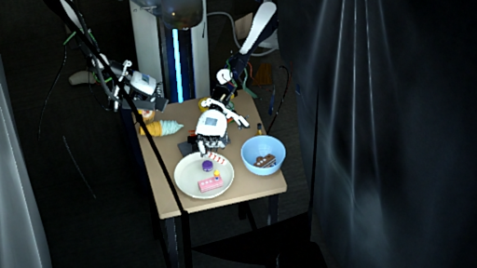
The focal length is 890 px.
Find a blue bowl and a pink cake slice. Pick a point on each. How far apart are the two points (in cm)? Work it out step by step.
Blue bowl: at (249, 157), depth ≈ 304.2 cm
Pink cake slice: at (202, 186), depth ≈ 294.0 cm
Gap across the image ≈ 18.0 cm
Depth gap = 304.2 - 294.0 = 10.2 cm
Total distance = √(gap across the image² + depth gap²) = √(18.0² + 10.2²) = 20.7 cm
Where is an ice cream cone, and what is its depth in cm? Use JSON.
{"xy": [167, 128], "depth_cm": 311.4}
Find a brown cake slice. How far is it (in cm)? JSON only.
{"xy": [265, 159], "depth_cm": 300.7}
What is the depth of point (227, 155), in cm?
307.6
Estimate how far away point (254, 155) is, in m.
3.055
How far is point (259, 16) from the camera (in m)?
3.008
